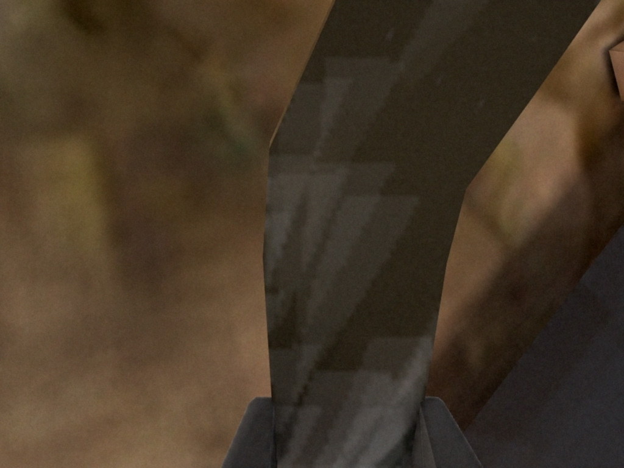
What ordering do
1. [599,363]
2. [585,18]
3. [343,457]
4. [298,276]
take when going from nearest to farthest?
[585,18] < [298,276] < [343,457] < [599,363]

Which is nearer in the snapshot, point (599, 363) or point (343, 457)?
point (343, 457)

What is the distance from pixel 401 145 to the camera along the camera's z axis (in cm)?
7.2

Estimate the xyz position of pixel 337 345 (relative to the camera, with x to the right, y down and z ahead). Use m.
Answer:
(0.003, 0.014, 0.091)

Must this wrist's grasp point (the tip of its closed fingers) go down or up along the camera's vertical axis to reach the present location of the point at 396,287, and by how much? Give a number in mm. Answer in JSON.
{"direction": "up", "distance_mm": 21}

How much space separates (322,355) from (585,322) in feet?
0.424

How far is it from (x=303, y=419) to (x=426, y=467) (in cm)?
1.8

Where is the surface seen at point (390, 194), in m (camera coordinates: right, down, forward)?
(0.008, -0.004, 0.076)

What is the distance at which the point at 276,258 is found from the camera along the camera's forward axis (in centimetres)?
8.2

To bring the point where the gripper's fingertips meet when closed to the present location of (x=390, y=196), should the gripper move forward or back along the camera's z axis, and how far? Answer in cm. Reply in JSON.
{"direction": "back", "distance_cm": 3.0}

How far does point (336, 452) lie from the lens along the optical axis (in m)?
0.107

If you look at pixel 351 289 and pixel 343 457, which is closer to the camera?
pixel 351 289

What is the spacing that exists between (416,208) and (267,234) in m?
0.016

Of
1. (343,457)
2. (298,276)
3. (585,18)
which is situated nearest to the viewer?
(585,18)

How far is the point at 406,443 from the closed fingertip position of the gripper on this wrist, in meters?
0.010

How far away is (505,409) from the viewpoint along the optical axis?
0.655ft

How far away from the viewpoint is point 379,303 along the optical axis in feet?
0.283

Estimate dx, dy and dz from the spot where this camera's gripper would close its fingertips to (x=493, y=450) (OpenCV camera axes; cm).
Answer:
(4.4, 3.1, 9.0)

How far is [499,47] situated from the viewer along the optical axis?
6.4cm

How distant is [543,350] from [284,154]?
15.2 centimetres

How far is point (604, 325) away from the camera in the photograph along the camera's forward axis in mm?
194

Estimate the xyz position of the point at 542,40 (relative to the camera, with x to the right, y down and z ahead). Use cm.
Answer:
(2.1, -1.7, 6.4)

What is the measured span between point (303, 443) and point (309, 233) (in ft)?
0.133

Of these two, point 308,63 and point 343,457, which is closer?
point 308,63

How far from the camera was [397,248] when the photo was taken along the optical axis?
0.264 feet

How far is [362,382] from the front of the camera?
0.316ft

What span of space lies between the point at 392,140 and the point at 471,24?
0.014 m
